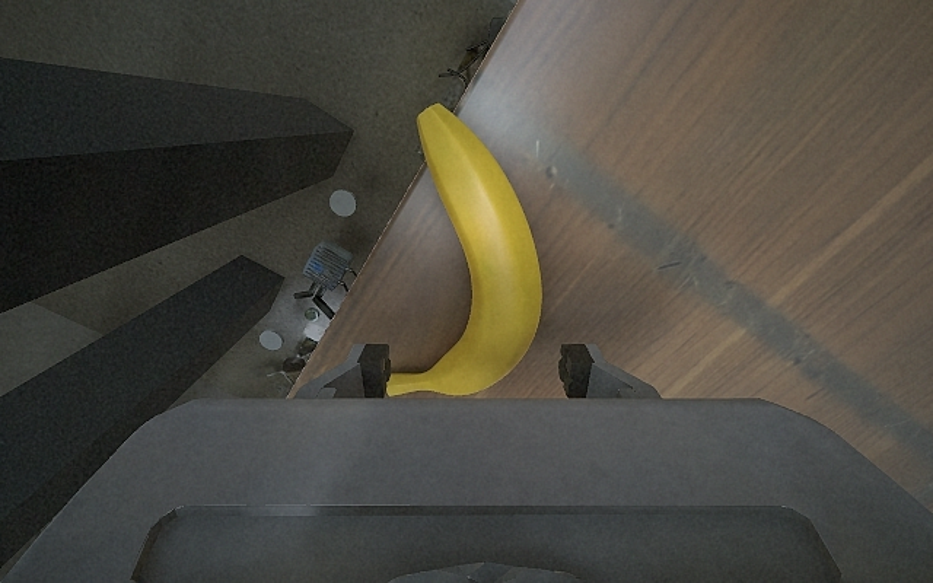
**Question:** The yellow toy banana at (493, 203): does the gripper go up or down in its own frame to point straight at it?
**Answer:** up

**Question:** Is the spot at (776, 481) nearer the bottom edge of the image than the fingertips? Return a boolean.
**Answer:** true

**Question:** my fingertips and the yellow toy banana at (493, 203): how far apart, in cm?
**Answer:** around 7.0 cm

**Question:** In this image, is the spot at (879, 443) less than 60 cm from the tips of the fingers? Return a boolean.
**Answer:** true

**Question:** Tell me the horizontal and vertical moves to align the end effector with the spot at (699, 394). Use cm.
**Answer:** right: 15.6 cm and down: 7.3 cm

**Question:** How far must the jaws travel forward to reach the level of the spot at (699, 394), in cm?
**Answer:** around 6.0 cm

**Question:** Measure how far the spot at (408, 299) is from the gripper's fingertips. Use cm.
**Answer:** around 7.2 cm

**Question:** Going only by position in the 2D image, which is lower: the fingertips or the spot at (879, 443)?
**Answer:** the spot at (879, 443)

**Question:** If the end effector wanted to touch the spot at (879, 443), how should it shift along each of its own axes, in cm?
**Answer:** right: 30.0 cm, down: 11.8 cm and forward: 5.9 cm

